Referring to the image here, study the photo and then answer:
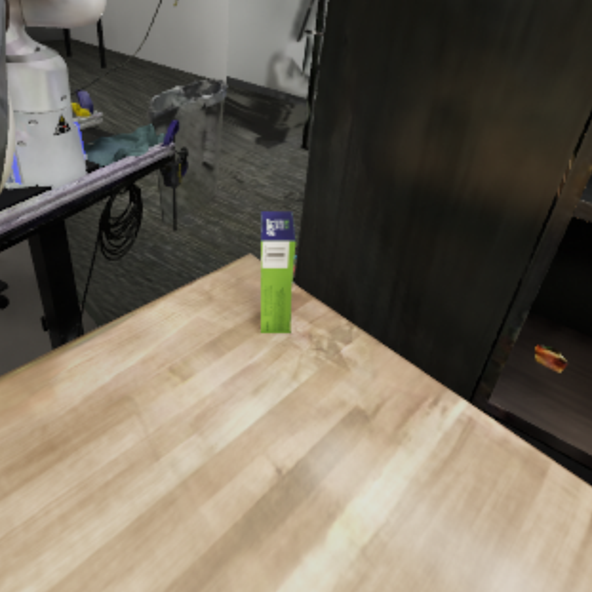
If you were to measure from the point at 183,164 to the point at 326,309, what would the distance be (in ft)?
2.53

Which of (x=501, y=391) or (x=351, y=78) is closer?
(x=351, y=78)

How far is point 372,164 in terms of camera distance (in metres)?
0.72

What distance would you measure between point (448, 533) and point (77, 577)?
0.28 meters

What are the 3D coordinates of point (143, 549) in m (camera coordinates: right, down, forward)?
(-0.112, 0.174, 0.376)

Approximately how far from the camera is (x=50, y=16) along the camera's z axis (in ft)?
2.15

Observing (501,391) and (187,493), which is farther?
(501,391)

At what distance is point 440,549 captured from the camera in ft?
1.32

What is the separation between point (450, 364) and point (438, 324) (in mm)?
78

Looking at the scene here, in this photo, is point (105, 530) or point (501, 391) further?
point (501, 391)

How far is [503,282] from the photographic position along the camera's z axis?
2.325 ft

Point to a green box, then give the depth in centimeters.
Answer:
(282,282), 49.8 centimeters

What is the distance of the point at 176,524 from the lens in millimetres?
391

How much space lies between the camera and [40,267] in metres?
1.00

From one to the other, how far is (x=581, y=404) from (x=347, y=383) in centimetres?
54.5

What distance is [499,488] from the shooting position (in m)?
0.45

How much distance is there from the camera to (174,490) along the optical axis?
1.342 ft

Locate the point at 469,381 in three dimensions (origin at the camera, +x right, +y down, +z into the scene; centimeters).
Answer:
(29.0, 12.5, 84.2)
